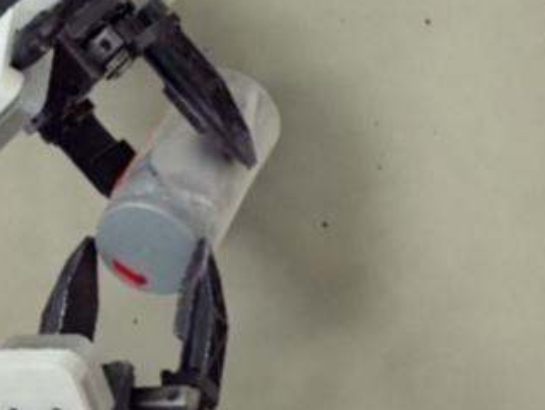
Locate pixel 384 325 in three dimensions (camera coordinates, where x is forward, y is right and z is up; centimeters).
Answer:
(192.9, 5.2, -5.5)

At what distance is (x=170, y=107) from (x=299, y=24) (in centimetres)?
9.9

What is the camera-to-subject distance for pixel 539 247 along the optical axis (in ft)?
6.309

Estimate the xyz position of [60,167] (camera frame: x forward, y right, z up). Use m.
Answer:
(1.951, -0.099, 0.018)

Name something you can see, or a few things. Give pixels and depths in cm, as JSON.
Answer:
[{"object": "grey jar lid", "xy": [155, 259], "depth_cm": 181.6}]

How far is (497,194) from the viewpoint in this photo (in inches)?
75.85

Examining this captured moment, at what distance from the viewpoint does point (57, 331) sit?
1796mm

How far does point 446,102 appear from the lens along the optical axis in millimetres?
1932

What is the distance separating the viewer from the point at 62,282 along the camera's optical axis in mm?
1806

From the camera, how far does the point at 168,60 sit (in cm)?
183.2

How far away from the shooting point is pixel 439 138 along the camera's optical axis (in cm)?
193.1

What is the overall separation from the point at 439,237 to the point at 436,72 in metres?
0.076

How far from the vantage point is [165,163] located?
182.3 centimetres
